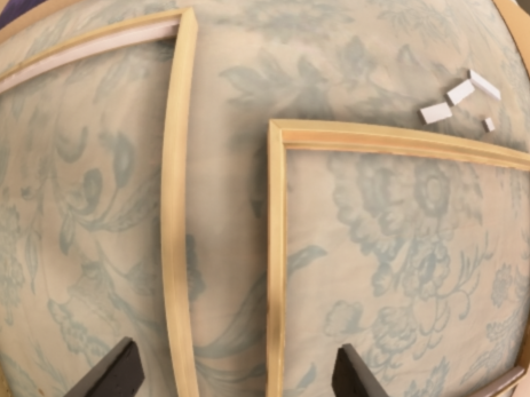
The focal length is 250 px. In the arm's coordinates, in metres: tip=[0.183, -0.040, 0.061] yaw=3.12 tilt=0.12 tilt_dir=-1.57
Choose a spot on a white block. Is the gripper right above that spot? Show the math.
White block: at (435, 113)
Spot straight below the gripper: (239, 338)
Error right in the picture ≈ 0.128 m
Error up in the picture ≈ 0.134 m
Picture right, in the arm's axes = (cos(yaw), sin(yaw)) = (cos(3.12), sin(3.12)) = (-1.000, 0.022)
Picture up, in the arm's axes = (-sin(yaw), cos(yaw)) = (-0.022, -1.000)
Move = error right × picture right + error up × picture up = 0.128 × (-1.000, 0.022) + 0.134 × (-0.022, -1.000) = (-0.131, -0.131) m
New position = tip + move = (0.183, -0.040) + (-0.131, -0.131) = (0.052, -0.171) m
Length of the move = √((-0.131)² + (-0.131)²) = 0.185 m
Lined up (within 0.02 m)? 0.185 ≥ 0.02, so no
